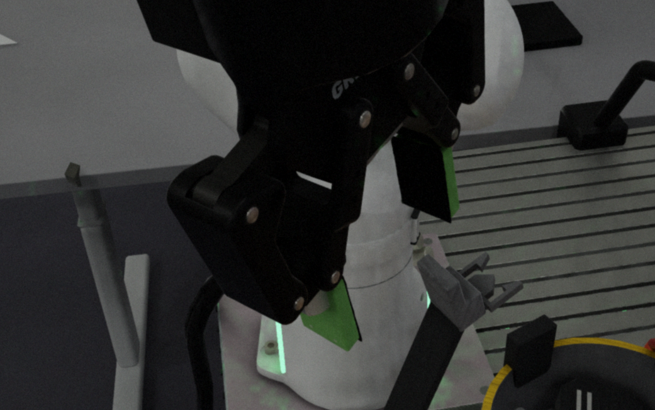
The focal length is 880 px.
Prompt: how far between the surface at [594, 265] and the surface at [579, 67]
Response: 0.5 metres

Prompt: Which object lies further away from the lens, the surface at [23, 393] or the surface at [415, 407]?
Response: the surface at [23, 393]

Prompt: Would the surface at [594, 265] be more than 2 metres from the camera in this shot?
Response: no

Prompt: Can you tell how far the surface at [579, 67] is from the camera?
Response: 1.3 metres

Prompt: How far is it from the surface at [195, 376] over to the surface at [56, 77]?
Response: 0.6 metres

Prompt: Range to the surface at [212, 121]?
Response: 1.2 metres

